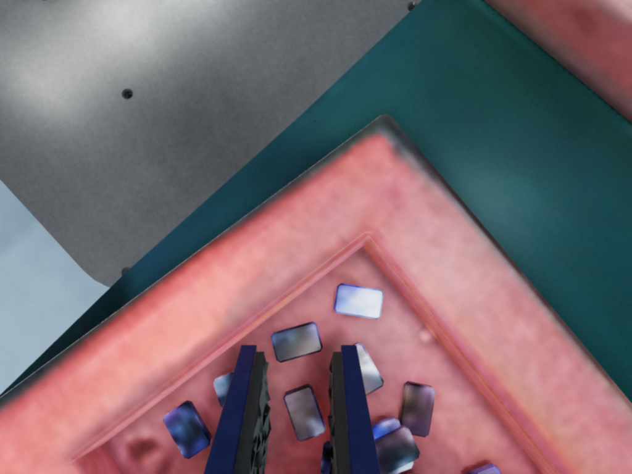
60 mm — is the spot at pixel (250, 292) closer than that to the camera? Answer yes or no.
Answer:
no
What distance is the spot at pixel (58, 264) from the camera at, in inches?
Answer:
33.3
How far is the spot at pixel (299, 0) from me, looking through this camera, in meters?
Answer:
0.513
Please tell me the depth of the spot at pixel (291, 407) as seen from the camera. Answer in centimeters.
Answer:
11.9
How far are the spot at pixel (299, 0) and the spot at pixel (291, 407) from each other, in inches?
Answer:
20.2
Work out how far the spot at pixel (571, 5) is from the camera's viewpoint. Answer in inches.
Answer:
5.4
